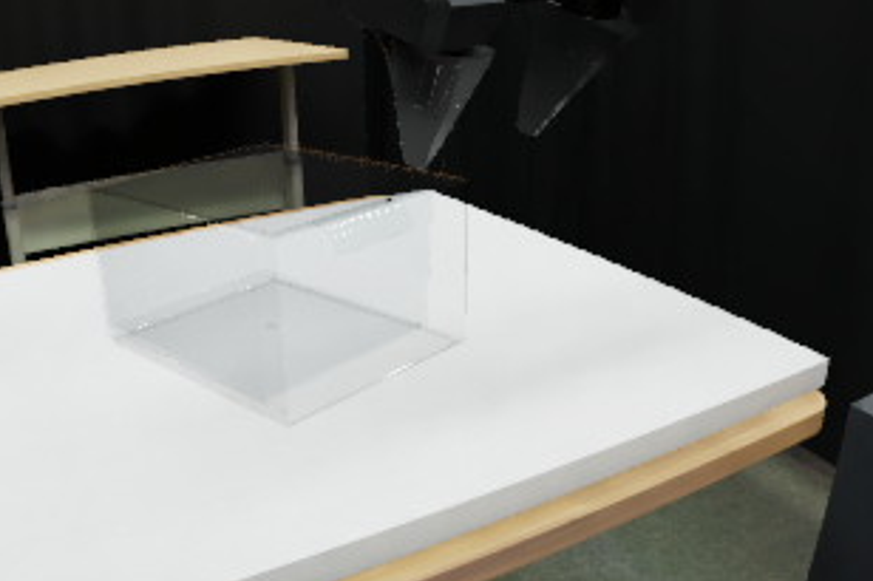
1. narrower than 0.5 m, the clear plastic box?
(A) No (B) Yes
(B) Yes
